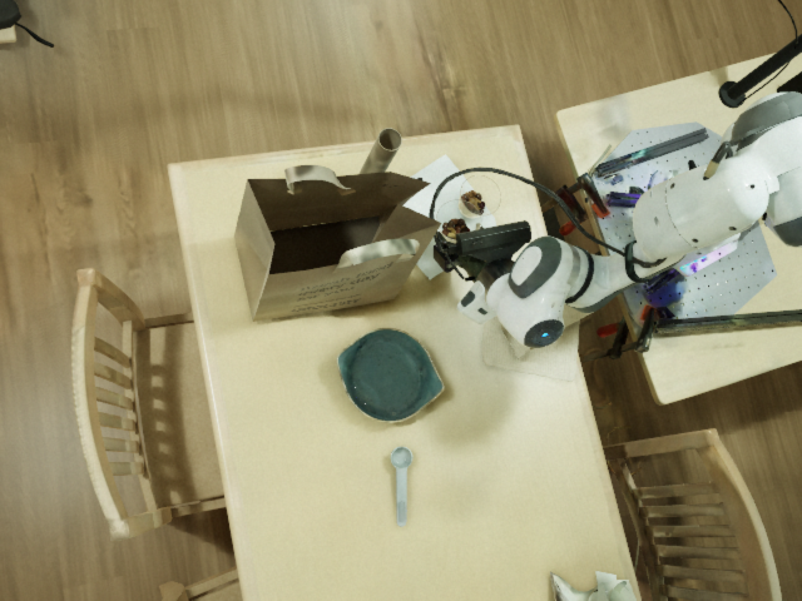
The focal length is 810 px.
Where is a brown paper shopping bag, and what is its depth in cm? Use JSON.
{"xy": [375, 252], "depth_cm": 120.8}
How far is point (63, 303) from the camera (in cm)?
222.8
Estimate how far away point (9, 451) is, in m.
2.115
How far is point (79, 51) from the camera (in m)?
2.397
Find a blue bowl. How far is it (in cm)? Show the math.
Pixel: (376, 380)
Edges: (367, 332), (410, 418)
Span in the image = √((410 − 367)² + (418 − 332)²) = 96 px
True span ≈ 18.4 cm
Distance from the camera = focal length × true span ÷ span in the image = 810 × 18.4 ÷ 96 = 155.2 cm
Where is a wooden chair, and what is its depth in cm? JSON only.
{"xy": [704, 440], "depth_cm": 162.9}
